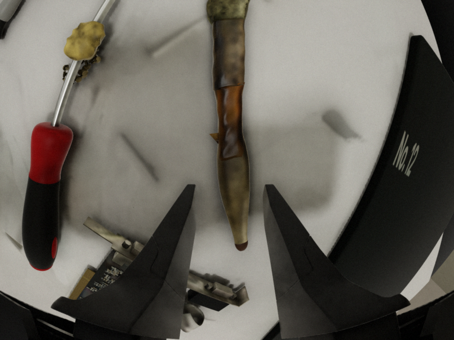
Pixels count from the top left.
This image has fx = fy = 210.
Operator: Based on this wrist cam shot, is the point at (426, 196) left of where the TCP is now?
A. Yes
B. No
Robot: B. No
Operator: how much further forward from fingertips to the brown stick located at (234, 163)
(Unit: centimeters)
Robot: 1.4 cm
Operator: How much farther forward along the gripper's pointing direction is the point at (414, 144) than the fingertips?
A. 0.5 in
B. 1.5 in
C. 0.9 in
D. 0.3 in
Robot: B. 1.5 in
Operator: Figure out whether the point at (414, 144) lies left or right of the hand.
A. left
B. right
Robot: B. right
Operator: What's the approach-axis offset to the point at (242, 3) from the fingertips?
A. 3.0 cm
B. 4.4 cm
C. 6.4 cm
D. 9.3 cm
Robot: B. 4.4 cm
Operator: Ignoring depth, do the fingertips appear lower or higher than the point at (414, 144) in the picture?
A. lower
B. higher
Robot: A. lower
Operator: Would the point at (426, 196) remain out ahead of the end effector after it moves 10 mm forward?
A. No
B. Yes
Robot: B. Yes
